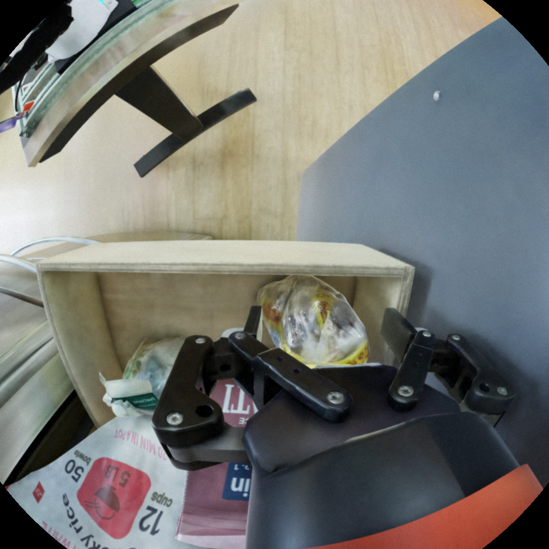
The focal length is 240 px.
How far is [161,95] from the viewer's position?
1.539 feet

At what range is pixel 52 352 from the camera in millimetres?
181

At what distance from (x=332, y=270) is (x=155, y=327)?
220 millimetres

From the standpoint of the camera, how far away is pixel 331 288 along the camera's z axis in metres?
0.186

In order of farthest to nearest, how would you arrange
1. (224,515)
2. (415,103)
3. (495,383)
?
(415,103) → (224,515) → (495,383)

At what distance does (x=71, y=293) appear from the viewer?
188mm

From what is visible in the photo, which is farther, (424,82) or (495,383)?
(424,82)

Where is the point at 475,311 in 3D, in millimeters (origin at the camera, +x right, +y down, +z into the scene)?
(124, 23, 108)

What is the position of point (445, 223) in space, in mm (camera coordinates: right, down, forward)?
(126, -38, 141)

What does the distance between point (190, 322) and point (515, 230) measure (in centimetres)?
29.6

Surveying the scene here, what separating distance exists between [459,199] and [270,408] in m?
0.169

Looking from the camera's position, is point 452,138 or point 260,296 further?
point 260,296

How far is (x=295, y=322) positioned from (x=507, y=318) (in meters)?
0.145

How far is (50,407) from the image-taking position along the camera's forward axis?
0.155 meters

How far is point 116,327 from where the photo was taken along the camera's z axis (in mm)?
256

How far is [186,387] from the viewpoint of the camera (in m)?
0.073

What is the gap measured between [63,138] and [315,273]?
2.008 ft

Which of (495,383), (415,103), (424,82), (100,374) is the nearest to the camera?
(495,383)

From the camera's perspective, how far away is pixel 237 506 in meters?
0.110

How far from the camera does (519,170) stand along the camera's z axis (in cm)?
6.8

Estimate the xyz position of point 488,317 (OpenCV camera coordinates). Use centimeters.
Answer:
(12.5, 2.5, 9.7)
